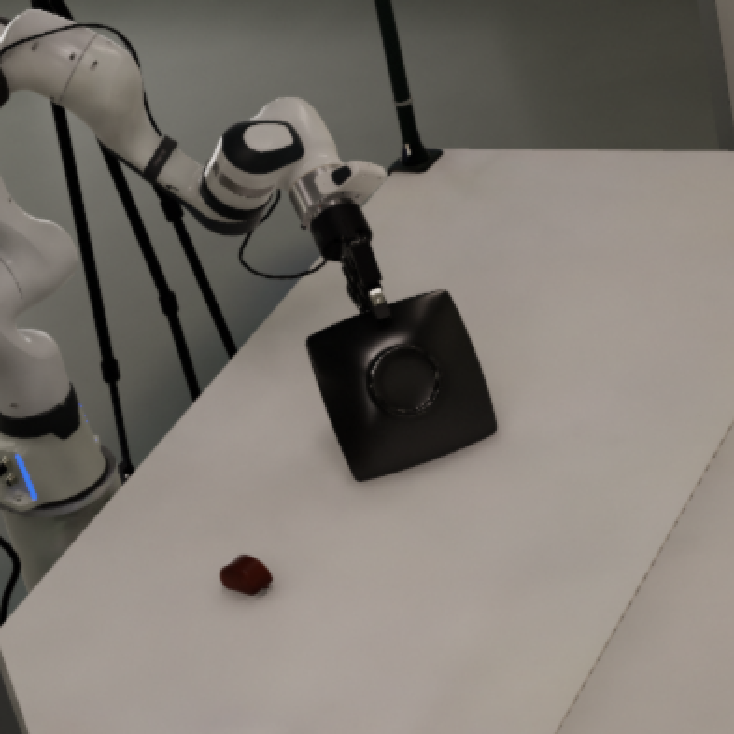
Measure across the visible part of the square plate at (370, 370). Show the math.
True span ≈ 21.3 cm
Edge pixels: (327, 409), (478, 359)
Span in pixels = √((478 - 327)² + (409 - 359)²) = 159 px
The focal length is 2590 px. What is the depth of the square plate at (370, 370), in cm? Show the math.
Distance = focal length × true span / span in pixels = 2590 × 21.3 / 159 = 347.0 cm
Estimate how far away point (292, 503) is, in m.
3.412
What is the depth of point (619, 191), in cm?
398.4
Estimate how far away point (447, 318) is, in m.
3.445
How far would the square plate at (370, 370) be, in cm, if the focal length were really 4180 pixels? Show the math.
Distance = focal length × true span / span in pixels = 4180 × 21.3 / 159 = 560.0 cm
